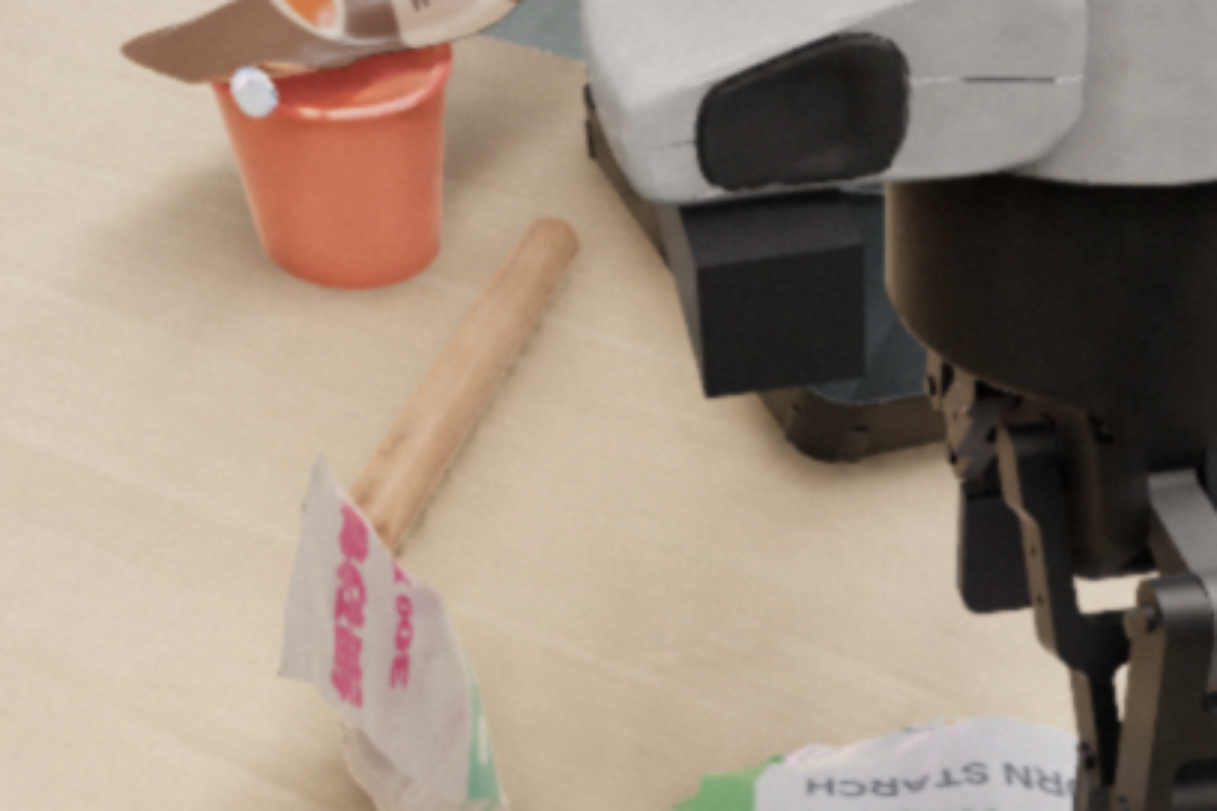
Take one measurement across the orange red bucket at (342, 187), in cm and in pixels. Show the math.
Real span ≈ 9.0 cm
Opposite edges: (245, 189), (442, 186)
Span in the image = sqrt((442 - 245)^2 + (189 - 186)^2) = 197 px
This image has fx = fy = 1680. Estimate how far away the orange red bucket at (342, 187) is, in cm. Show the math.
Distance from the camera = focal length * real span / span in the image = 1680 * 9.0 / 197 = 76.8 cm
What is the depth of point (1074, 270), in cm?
26.5
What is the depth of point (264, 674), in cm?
59.4
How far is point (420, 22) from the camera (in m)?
0.733
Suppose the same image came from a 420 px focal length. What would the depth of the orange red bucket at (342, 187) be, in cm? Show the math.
Distance from the camera = focal length * real span / span in the image = 420 * 9.0 / 197 = 19.2 cm
